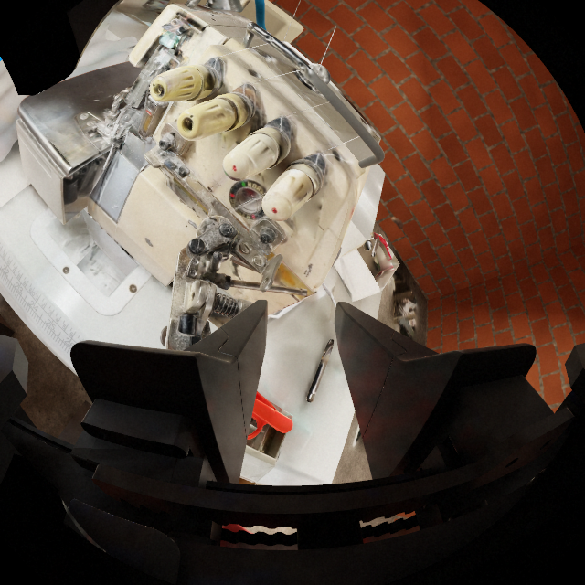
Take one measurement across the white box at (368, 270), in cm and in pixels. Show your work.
Actual size ≈ 8.8 cm
Opposite edges: (354, 246), (381, 291)
Size in pixels = √((381 − 354)² + (291 − 246)²) = 52 px
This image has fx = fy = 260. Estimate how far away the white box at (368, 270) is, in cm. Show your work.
Depth = focal length × actual size / size in pixels = 260 × 8.8 / 52 = 44.0 cm
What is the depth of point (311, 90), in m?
0.14
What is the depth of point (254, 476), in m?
0.25
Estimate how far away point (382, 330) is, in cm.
8.0
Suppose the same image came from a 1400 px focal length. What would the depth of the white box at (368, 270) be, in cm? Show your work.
Depth = focal length × actual size / size in pixels = 1400 × 8.8 / 52 = 236.9 cm
